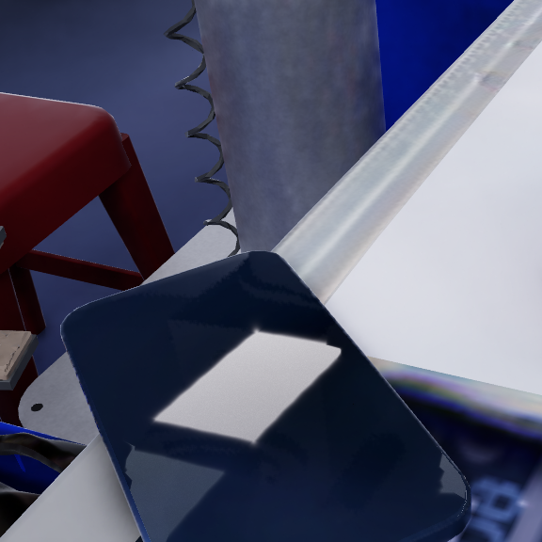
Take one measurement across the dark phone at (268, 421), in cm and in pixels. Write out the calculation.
Physical span ≈ 8.3 cm
Opposite edges: (119, 481), (383, 376)
Span in the image = √((383 - 119)² + (481 - 376)²) = 284 px
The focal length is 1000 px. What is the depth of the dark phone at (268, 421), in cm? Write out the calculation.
Depth = focal length × physical span / span in the image = 1000 × 8.3 / 284 = 29.2 cm
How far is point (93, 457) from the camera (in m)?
0.30
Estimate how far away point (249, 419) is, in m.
0.29
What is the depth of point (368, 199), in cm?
40.9
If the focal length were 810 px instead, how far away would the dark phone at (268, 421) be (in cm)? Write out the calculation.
Depth = focal length × physical span / span in the image = 810 × 8.3 / 284 = 23.7 cm
